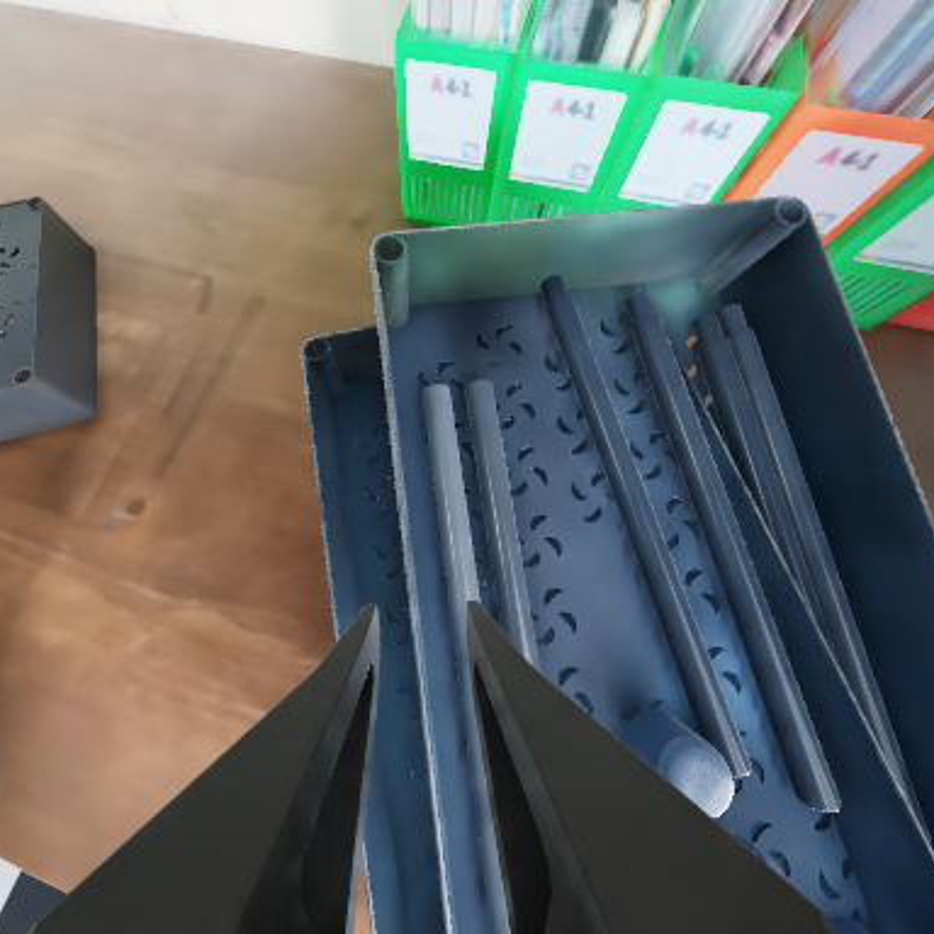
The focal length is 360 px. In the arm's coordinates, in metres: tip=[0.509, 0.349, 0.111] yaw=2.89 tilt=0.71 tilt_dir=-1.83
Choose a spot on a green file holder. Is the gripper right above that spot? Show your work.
Green file holder: pixel (687, 127)
Where the gripper would land: (423, 604)
Offset right in the picture: about 0.213 m
Offset up in the picture: about 0.332 m
Picture right, in the arm's axes = (cos(yaw), sin(yaw)) = (cos(2.89), sin(2.89)) = (-0.969, 0.249)
Picture up, in the arm's axes = (-sin(yaw), cos(yaw)) = (-0.249, -0.969)
Move = offset right * picture right + offset up * picture up = 0.213 * (-0.969, 0.249) + 0.332 * (-0.249, -0.969) = (-0.289, -0.269) m
New position = tip + move = (0.509, 0.349) + (-0.289, -0.269) = (0.220, 0.080) m
Length of the move = sqrt((-0.289)^2 + (-0.269)^2) = 0.395 m
Lined up (within 0.02 m)? 0.395 >= 0.02, so no
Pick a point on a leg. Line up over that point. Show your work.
Leg: pixel (492, 463)
Where the gripper would land: (423, 604)
Offset right in the picture: about 0.040 m
Offset up in the picture: about 0.070 m
Picture right, in the arm's axes = (cos(yaw), sin(yaw)) = (cos(2.89), sin(2.89)) = (-0.969, 0.249)
Picture up, in the arm's axes = (-sin(yaw), cos(yaw)) = (-0.249, -0.969)
Move = offset right * picture right + offset up * picture up = 0.040 * (-0.969, 0.249) + 0.070 * (-0.249, -0.969) = (-0.056, -0.058) m
New position = tip + move = (0.509, 0.349) + (-0.056, -0.058) = (0.453, 0.291) m
Length of the move = sqrt((-0.056)^2 + (-0.058)^2) = 0.081 m
Lined up already (within 0.02 m)? 0.081 >= 0.02, so no
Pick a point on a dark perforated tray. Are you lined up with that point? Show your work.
Dark perforated tray: pixel (47, 317)
Where the gripper would land: (423, 604)
Offset right in the picture: about -0.323 m
Offset up in the picture: about 0.246 m
Picture right, in the arm's axes = (cos(yaw), sin(yaw)) = (cos(2.89), sin(2.89)) = (-0.969, 0.249)
Picture up, in the arm's axes = (-sin(yaw), cos(yaw)) = (-0.249, -0.969)
Move = offset right * picture right + offset up * picture up = -0.323 * (-0.969, 0.249) + 0.246 * (-0.249, -0.969) = (0.252, -0.319) m
New position = tip + move = (0.509, 0.349) + (0.252, -0.319) = (0.761, 0.030) m
Length of the move = sqrt(0.252^2 + (-0.319)^2) = 0.407 m
Lined up (within 0.02 m)? 0.407 >= 0.02, so no
